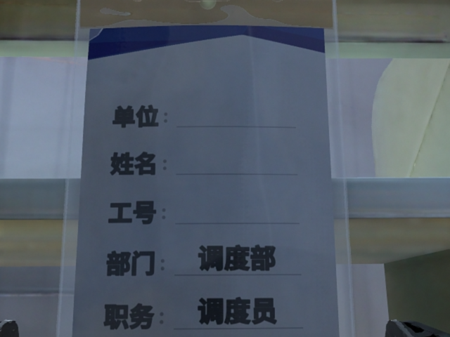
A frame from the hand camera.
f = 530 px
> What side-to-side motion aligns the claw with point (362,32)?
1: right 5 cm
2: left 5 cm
1
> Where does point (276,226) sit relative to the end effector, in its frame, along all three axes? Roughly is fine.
Right 2 cm; up 2 cm; forward 1 cm.
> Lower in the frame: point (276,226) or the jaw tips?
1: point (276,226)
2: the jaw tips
2
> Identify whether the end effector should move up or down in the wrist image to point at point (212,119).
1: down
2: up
2
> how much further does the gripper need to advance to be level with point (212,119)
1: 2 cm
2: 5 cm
1
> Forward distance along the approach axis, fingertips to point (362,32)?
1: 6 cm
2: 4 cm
1
